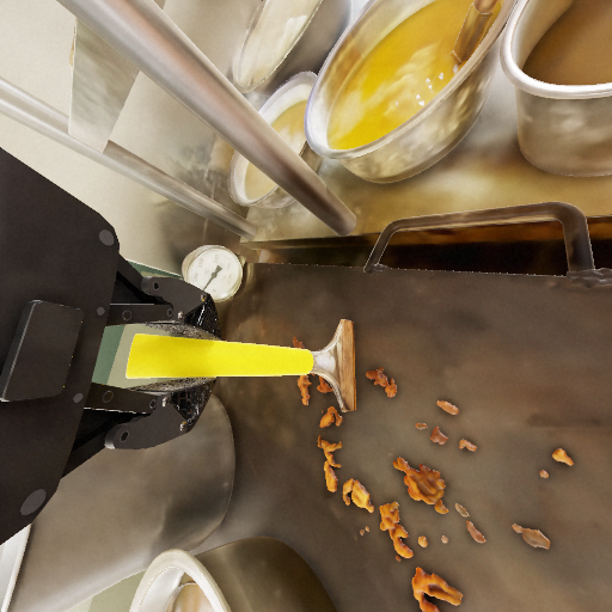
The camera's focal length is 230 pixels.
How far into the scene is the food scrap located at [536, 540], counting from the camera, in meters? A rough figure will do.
around 0.16 meters
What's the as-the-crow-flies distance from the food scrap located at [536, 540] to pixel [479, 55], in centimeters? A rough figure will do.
around 36 centimeters
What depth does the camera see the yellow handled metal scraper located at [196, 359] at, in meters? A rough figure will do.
around 0.16 meters
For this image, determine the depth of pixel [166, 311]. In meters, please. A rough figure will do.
around 0.11 meters
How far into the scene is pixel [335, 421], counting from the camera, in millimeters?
around 271 millimeters
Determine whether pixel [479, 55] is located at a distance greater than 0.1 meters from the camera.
yes
